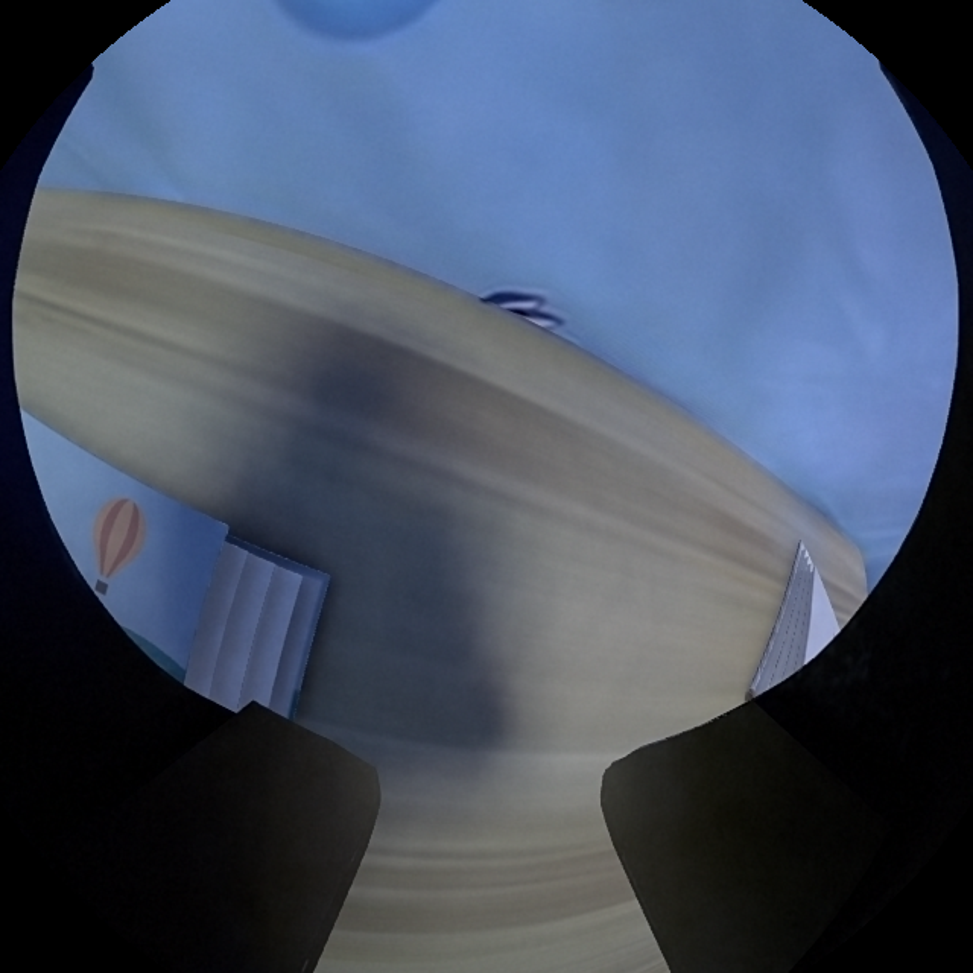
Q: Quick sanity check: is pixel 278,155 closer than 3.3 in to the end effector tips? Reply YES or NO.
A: NO
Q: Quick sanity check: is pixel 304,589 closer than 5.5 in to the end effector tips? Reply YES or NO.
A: YES
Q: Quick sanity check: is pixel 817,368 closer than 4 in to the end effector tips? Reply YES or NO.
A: NO
